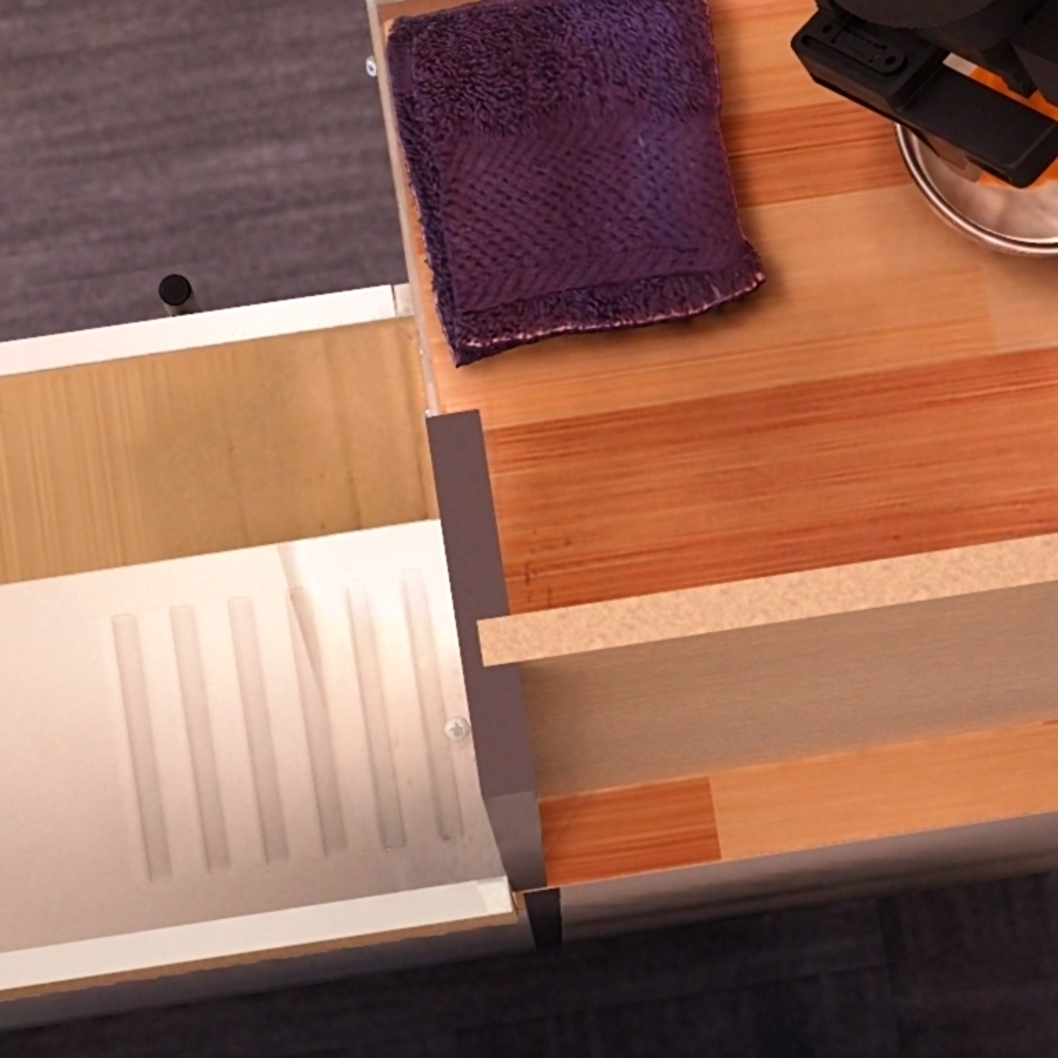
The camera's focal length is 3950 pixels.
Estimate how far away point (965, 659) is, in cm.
101.0
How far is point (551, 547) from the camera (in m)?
1.272
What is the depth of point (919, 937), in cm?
178.8
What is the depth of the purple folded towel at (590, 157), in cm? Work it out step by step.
Physical size ≈ 10.3 cm
Endpoints: (412, 194), (721, 131)
Size in the image = √((721 − 412)² + (194 − 131)²) = 315 px
Depth = focal length × physical size / size in the image = 3950 × 10.3 / 315 = 129.2 cm
